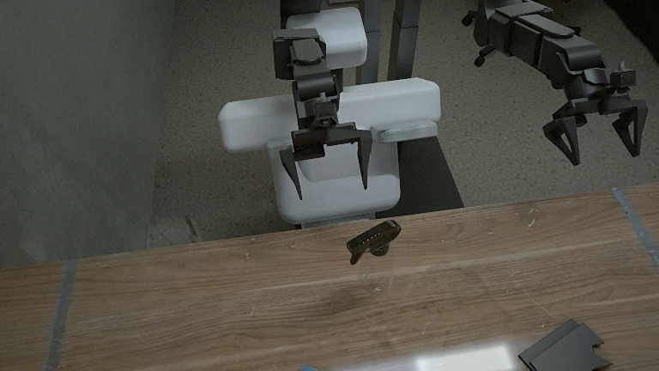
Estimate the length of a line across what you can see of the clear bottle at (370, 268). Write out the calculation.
Real size ≈ 5.7 cm
Opposite edges: (357, 267), (393, 270)
Apparent size = sqrt((393 - 357)^2 + (270 - 267)^2) = 36 px
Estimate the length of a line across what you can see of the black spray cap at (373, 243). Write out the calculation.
Real size ≈ 8.4 cm
Opposite edges: (351, 255), (401, 228)
Apparent size = sqrt((401 - 351)^2 + (255 - 228)^2) = 57 px
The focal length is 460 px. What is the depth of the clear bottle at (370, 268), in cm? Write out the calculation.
Depth = focal length * real size / apparent size = 460 * 5.7 / 36 = 72.8 cm
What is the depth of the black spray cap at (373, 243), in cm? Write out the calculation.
Depth = focal length * real size / apparent size = 460 * 8.4 / 57 = 67.8 cm
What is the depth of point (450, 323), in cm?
75.5
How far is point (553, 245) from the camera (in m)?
0.836
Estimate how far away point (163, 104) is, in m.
2.346
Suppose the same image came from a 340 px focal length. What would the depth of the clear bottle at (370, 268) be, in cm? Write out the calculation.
Depth = focal length * real size / apparent size = 340 * 5.7 / 36 = 53.8 cm
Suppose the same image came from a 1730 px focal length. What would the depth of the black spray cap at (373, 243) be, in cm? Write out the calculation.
Depth = focal length * real size / apparent size = 1730 * 8.4 / 57 = 254.9 cm
